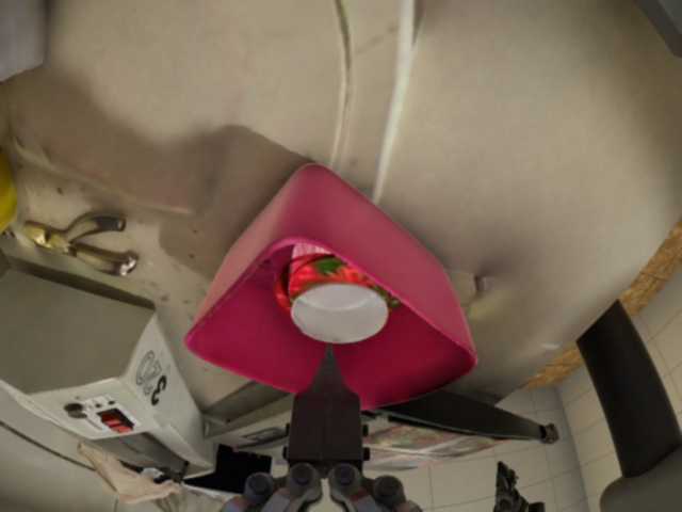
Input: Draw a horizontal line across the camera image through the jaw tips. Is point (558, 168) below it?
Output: no
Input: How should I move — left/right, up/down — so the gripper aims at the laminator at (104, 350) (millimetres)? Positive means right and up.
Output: (-162, -34)
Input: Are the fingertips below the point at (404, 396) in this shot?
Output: no
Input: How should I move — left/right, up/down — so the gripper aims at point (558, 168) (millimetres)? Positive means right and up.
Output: (126, 81)
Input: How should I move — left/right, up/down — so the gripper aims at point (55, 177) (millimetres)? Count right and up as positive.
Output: (-180, 84)
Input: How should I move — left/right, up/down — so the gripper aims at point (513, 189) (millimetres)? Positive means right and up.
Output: (99, 64)
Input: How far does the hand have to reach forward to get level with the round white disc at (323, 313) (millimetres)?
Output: 23
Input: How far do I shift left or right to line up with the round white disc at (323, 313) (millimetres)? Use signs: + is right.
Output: -4
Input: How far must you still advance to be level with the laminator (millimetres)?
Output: 7
